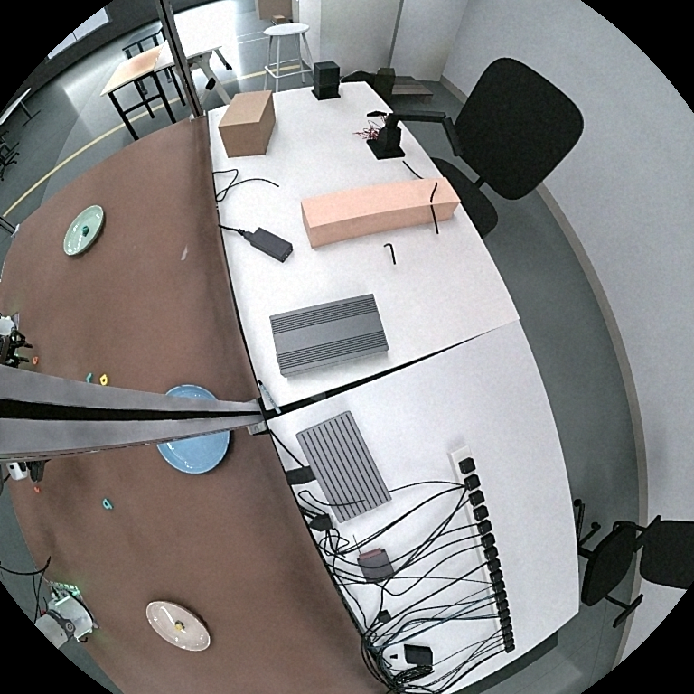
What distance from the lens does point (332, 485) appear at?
0.527m

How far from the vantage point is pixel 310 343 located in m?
0.577

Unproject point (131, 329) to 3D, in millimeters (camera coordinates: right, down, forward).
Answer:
(-566, -46, 610)

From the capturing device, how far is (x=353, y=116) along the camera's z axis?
0.829 meters

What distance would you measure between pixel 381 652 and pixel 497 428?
708 millimetres

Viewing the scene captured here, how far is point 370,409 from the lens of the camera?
62.2 centimetres

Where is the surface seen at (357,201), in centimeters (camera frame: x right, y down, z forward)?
(2.5, -34.7, 62.5)

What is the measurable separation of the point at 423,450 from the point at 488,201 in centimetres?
113.2

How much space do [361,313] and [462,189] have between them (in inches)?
37.60

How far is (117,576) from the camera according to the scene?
0.451 metres

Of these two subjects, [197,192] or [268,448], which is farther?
[197,192]

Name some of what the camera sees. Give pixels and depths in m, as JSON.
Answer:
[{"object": "dark grey power supply", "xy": [337, 325], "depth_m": 0.589}, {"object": "black stand", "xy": [330, 89], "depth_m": 0.809}, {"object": "cardboard box", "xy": [252, 128], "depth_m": 0.643}, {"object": "green plate", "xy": [94, 225], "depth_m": 0.660}]

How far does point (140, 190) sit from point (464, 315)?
1.099 m

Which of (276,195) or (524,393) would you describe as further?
(276,195)

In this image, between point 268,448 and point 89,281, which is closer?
point 268,448

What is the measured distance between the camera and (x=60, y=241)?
0.646 meters

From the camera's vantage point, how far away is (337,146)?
2.565ft

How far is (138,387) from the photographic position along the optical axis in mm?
582
